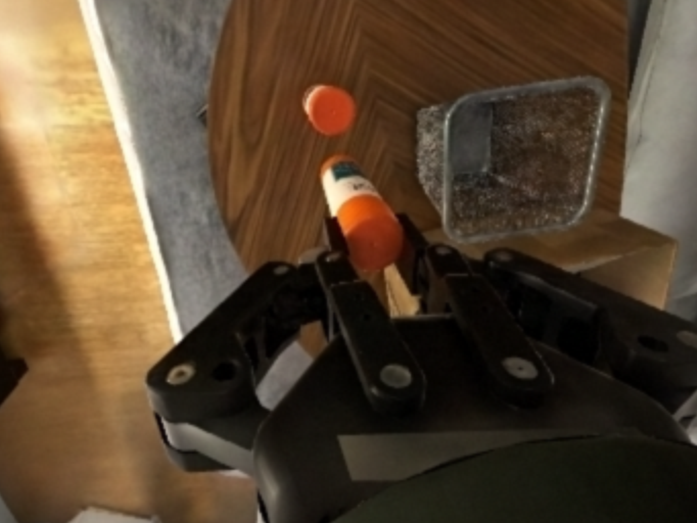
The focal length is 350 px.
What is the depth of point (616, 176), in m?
0.35
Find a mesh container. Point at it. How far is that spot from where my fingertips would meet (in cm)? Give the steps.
Where the fingertips would meet: at (364, 234), depth ~ 17.0 cm
Mesh container: at (448, 144), depth ~ 21.7 cm
Ahead = object depth - fingertip depth = 21.7 - 17.0 = 4.7 cm
Right of the fingertips ~ 5.9 cm
Down from the fingertips ~ -5.5 cm
Straight-line distance = sqrt(ahead**2 + right**2 + down**2) = sqrt(4.7**2 + 5.9**2 + (-5.5)**2) = 9.3 cm
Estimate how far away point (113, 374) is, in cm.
162.5
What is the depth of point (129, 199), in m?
1.30
